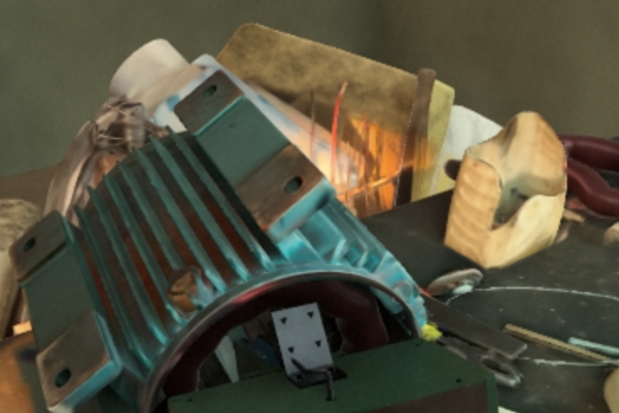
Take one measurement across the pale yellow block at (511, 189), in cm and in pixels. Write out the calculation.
Real size ≈ 10.3 cm
Endpoints: (456, 176), (563, 203)
Size in the image = √((563 − 456)² + (203 − 176)²) = 110 px
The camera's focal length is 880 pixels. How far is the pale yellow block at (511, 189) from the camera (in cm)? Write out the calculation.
Distance from the camera = focal length × real size ÷ size in the image = 880 × 10.3 ÷ 110 = 82.4 cm
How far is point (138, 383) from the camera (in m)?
0.488
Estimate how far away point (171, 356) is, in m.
0.471
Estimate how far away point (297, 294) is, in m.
0.502
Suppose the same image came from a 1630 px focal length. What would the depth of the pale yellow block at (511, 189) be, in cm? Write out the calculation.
Distance from the camera = focal length × real size ÷ size in the image = 1630 × 10.3 ÷ 110 = 152.6 cm
